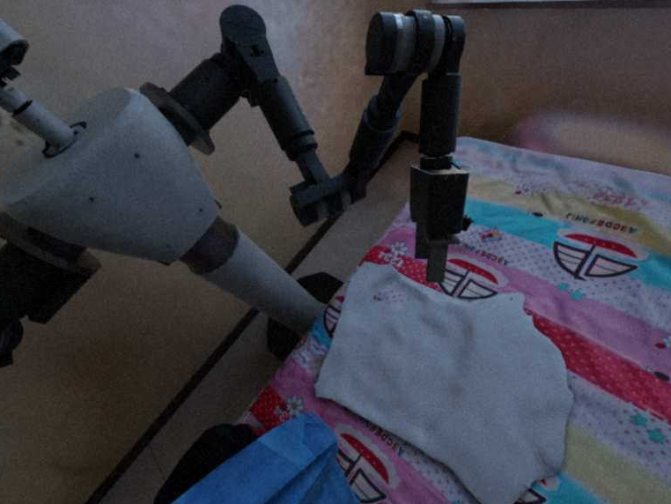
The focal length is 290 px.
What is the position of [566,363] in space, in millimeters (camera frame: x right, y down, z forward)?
(556, 268, 692)

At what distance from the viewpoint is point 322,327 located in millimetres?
941

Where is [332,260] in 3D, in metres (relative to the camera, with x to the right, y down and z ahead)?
(-0.018, 0.049, 1.694)

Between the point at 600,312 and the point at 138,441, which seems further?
the point at 138,441

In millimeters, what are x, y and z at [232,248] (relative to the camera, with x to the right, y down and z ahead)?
(-287, -9, 806)

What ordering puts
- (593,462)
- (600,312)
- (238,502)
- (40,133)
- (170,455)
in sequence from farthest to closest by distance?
(170,455) > (600,312) > (593,462) > (40,133) > (238,502)

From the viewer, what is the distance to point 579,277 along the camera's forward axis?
77.3 cm

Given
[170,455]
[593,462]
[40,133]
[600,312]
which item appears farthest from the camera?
[170,455]

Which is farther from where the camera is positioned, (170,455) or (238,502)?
(170,455)

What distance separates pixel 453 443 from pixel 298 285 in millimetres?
728

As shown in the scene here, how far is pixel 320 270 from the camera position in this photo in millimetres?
1687

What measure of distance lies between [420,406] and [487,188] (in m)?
0.728

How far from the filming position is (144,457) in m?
1.482

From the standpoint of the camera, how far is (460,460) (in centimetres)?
66.5

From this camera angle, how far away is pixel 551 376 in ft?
2.213

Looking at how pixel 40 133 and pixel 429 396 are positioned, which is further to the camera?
pixel 429 396

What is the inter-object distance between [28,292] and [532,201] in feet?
4.179

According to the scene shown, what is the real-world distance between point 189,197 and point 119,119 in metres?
0.180

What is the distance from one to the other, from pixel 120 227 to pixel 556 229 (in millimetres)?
1104

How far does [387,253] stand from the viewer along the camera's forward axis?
974mm

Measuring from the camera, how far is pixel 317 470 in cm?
38.8

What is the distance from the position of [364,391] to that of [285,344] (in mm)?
761

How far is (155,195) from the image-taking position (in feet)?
1.854
